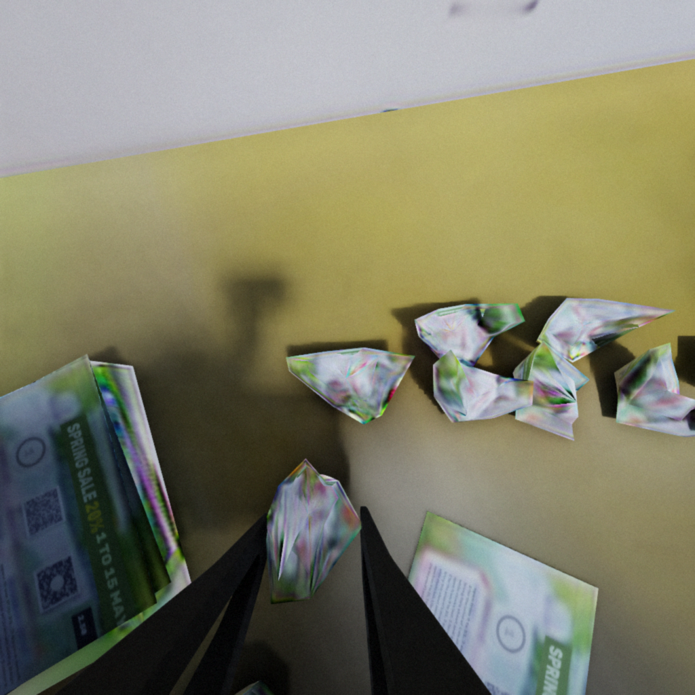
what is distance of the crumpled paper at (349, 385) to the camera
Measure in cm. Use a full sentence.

In this image, the depth of the crumpled paper at (349, 385) is roughly 12.9 centimeters.

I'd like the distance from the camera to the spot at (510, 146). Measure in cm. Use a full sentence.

The estimated depth of the spot at (510, 146) from the camera is 18.1 centimeters.

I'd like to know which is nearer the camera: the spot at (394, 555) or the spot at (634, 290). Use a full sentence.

Between the spot at (394, 555) and the spot at (634, 290), the one more in the foreground is the spot at (394, 555).

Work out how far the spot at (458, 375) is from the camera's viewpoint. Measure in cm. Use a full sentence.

The z-distance from the camera to the spot at (458, 375) is 11.0 centimeters.

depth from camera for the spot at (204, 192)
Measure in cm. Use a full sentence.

The camera sees the spot at (204, 192) at a depth of 17.5 centimeters.

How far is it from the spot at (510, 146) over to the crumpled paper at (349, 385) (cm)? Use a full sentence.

The segment joining the spot at (510, 146) and the crumpled paper at (349, 385) has a length of 25.3 centimeters.

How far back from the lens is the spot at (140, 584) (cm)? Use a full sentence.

The distance between the lens and the spot at (140, 584) is 10.2 centimeters.

